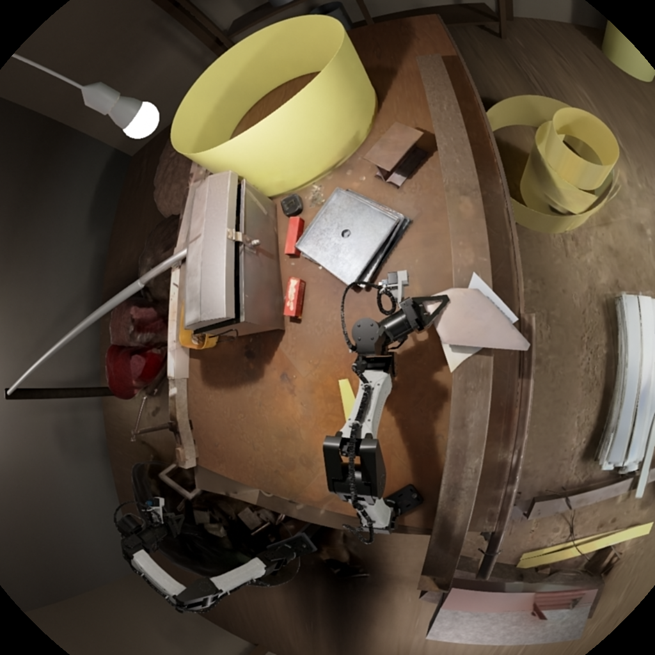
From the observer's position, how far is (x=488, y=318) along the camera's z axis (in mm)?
541

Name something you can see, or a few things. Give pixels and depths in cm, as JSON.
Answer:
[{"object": "wide yellow ring", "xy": [221, 102], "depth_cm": 98.2}, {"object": "metal tool box", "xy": [254, 289], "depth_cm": 76.9}, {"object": "pinkish-grey offcut", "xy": [484, 318], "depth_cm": 54.4}, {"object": "rusty girder offcut", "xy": [387, 159], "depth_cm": 69.1}, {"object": "silver metal plate", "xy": [329, 229], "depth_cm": 82.1}, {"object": "red box", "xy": [297, 291], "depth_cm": 83.5}]

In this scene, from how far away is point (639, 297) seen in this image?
82.3 centimetres

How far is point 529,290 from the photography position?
1.172m

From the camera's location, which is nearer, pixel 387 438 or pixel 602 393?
pixel 387 438

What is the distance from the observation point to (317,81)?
0.552m

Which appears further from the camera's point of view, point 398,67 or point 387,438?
point 398,67

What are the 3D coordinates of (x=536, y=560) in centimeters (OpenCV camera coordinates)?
(121.5, 134.9, 94.8)

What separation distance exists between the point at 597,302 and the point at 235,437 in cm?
179.3

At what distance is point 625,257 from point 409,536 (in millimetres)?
1992

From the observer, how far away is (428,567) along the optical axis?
0.545 metres

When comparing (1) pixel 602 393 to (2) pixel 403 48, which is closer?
(2) pixel 403 48

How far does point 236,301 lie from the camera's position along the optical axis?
80.2cm

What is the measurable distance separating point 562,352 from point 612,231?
2.543 feet

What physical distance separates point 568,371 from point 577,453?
45.1 centimetres

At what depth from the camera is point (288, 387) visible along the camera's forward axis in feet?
2.849

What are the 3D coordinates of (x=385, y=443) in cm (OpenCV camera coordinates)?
(15.8, 31.7, 73.0)

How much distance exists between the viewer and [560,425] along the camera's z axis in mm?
1051
